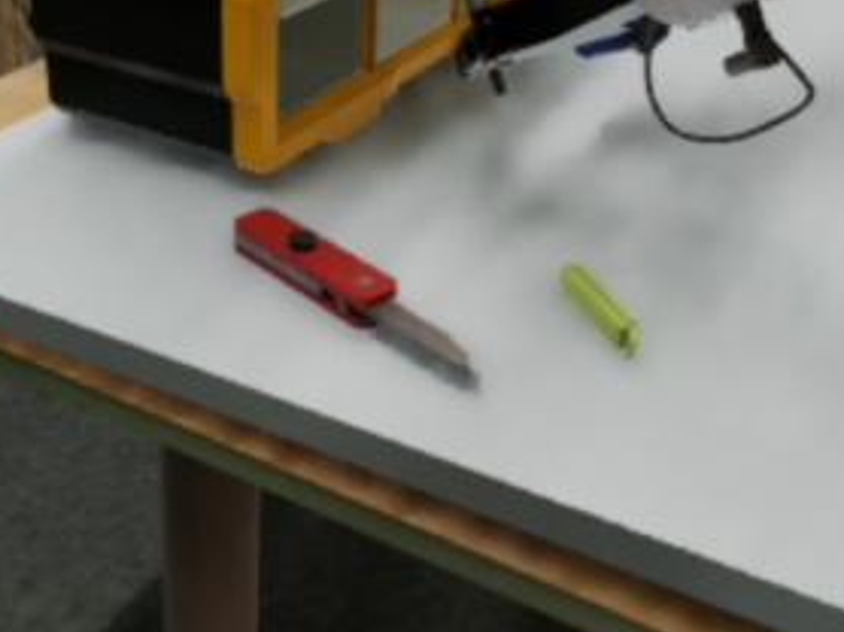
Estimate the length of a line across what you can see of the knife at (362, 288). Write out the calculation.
True size ≈ 2.9 cm
Edge pixels: (343, 321), (375, 267)
Size in pixels = √((375 - 343)² + (321 - 267)²) = 63 px
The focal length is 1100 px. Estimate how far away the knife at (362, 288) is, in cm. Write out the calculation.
Depth = focal length · true size / size in pixels = 1100 · 2.9 / 63 = 50.6 cm
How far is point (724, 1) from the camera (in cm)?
43.8
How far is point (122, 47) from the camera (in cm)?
59.7
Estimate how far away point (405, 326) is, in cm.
46.3
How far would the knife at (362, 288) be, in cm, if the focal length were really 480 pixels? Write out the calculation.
Depth = focal length · true size / size in pixels = 480 · 2.9 / 63 = 22.1 cm
